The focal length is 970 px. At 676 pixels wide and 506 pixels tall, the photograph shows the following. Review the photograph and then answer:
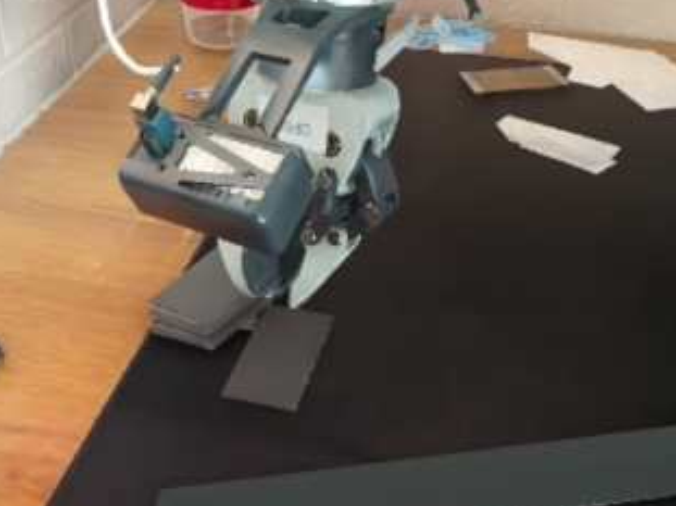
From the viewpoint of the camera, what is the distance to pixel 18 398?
0.47 meters

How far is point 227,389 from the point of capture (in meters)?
0.48

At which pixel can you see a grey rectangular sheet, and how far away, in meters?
(274, 372), 0.495 meters

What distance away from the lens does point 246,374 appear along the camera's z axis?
0.49m

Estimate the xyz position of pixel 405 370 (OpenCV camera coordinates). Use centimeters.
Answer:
(3.4, 6.0, 50.4)

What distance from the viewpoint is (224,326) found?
1.691ft

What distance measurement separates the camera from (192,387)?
19.09 inches

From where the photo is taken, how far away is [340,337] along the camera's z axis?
0.52 meters

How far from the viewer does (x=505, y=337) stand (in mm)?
530

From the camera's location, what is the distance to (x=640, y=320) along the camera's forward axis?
0.55 metres

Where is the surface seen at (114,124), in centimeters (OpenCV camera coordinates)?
(-17.1, -9.7, 72.2)

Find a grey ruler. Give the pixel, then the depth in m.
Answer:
[322,504], 0.424 m
